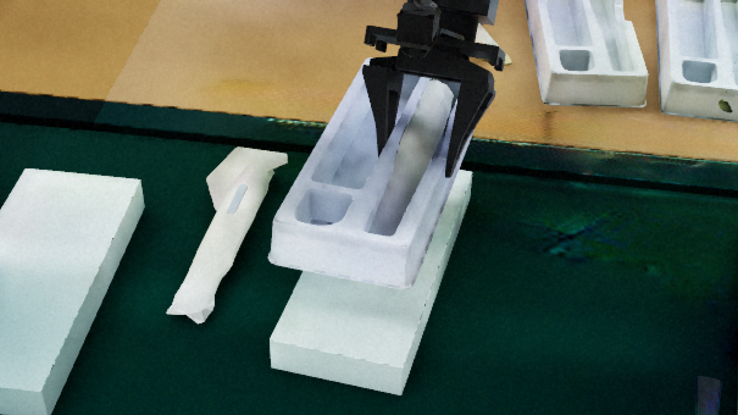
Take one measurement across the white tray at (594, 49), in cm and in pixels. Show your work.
Real size ≈ 12.2 cm
Edge pixels: (533, 53), (641, 53)
Apparent size = 641 − 533 = 108 px
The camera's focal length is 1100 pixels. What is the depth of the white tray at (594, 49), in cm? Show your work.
Distance from the camera = focal length × real size / apparent size = 1100 × 12.2 / 108 = 124.3 cm
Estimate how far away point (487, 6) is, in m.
0.81
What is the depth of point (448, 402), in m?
0.86
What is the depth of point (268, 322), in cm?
91.5
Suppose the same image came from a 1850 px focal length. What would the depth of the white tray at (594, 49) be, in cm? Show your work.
Distance from the camera = focal length × real size / apparent size = 1850 × 12.2 / 108 = 209.0 cm
